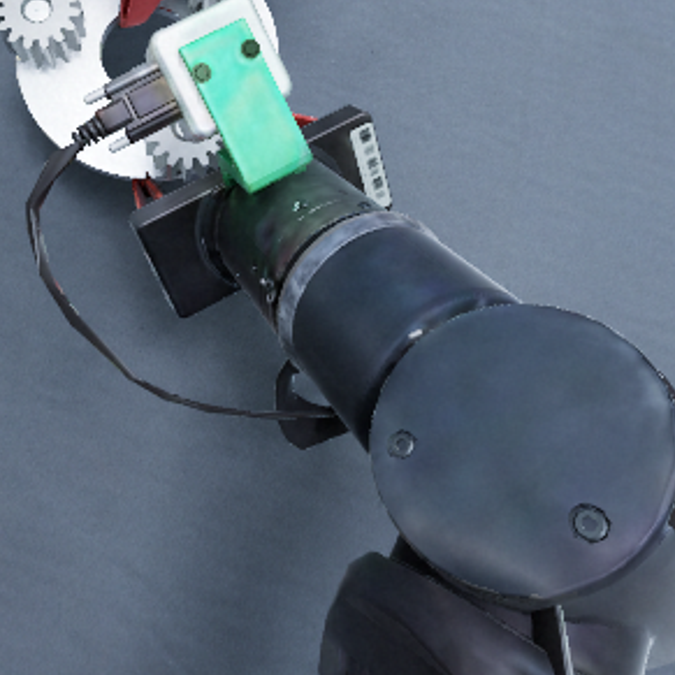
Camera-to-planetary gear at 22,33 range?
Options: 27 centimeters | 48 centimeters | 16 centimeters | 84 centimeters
27 centimeters
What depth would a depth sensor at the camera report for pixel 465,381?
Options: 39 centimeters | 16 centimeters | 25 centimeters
16 centimeters
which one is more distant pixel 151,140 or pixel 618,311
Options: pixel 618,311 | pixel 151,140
pixel 618,311
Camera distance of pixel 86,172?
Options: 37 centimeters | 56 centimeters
37 centimeters
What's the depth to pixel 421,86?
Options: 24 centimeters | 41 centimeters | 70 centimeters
41 centimeters
